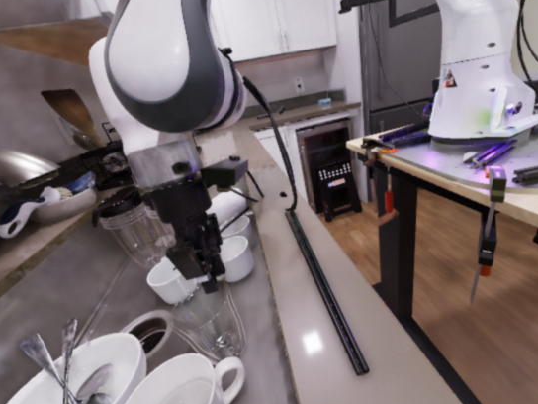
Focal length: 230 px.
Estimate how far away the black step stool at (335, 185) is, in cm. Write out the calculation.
Actual size ≈ 45.1 cm
Endpoints: (330, 163), (343, 213)
Apparent size = √((343 − 330)² + (213 − 163)²) = 52 px
Distance = focal length × actual size ÷ apparent size = 230 × 45.1 ÷ 52 = 199.5 cm
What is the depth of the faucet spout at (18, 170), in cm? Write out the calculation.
Actual size ≈ 4.3 cm
Endpoints: (16, 186), (21, 151)
Apparent size = √((21 − 16)² + (186 − 151)²) = 35 px
Distance = focal length × actual size ÷ apparent size = 230 × 4.3 ÷ 35 = 28.3 cm
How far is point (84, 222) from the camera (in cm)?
54.0
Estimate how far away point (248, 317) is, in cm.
42.7
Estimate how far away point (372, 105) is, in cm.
172.5
